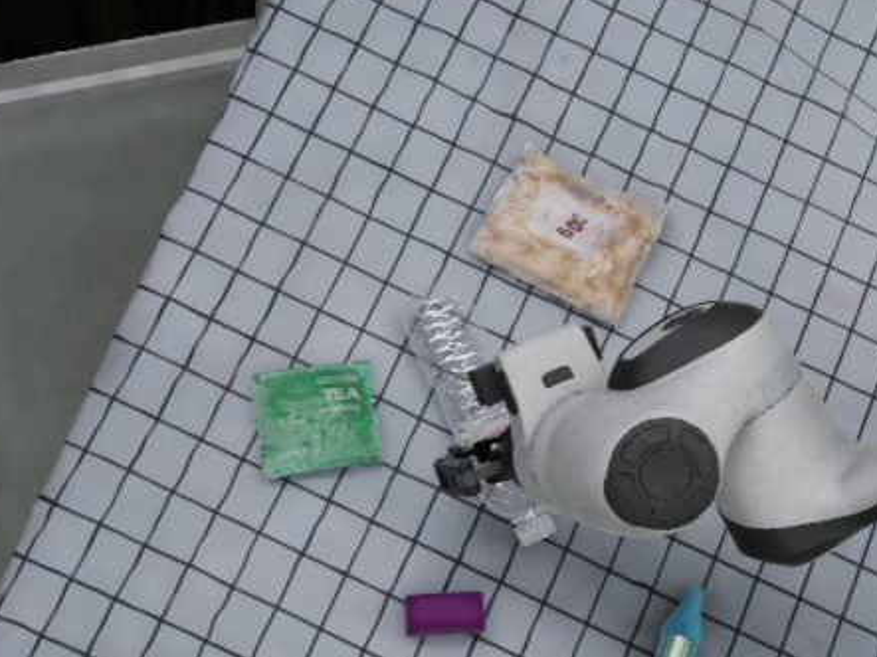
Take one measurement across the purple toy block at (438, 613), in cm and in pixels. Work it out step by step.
Physical size ≈ 6.3 cm
Edge pixels: (404, 615), (484, 611)
Size in pixels = √((484 - 404)² + (615 - 611)²) = 80 px
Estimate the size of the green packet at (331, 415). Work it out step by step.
Physical size ≈ 9.7 cm
Edge pixels: (255, 427), (373, 409)
Size in pixels = √((373 - 255)² + (427 - 409)²) = 119 px
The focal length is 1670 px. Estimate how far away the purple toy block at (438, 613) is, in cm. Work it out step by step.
Depth = focal length × physical size / size in pixels = 1670 × 6.3 / 80 = 131.5 cm
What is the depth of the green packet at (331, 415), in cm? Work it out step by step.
Depth = focal length × physical size / size in pixels = 1670 × 9.7 / 119 = 136.1 cm
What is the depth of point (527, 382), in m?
1.124
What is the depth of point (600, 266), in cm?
141.4
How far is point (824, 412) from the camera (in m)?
1.070
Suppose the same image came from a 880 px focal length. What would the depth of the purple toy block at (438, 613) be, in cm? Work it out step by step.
Depth = focal length × physical size / size in pixels = 880 × 6.3 / 80 = 69.3 cm
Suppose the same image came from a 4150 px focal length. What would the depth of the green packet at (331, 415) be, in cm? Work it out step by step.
Depth = focal length × physical size / size in pixels = 4150 × 9.7 / 119 = 338.3 cm
